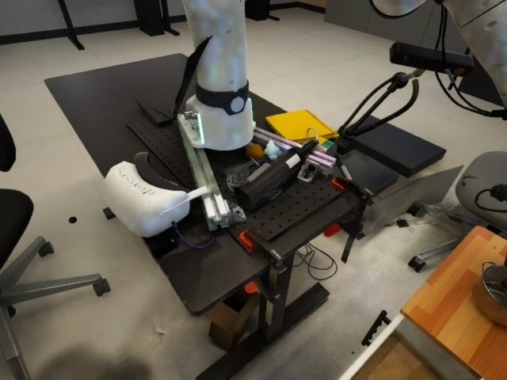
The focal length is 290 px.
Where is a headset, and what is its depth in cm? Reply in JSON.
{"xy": [158, 203], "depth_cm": 52.2}
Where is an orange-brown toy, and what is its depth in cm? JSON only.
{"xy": [259, 153], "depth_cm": 72.9}
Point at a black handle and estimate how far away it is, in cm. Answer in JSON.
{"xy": [382, 318], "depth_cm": 77.9}
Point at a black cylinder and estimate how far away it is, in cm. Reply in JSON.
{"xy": [255, 191], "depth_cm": 60.2}
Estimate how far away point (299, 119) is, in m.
0.91
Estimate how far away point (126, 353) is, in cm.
108.0
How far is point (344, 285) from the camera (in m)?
1.31
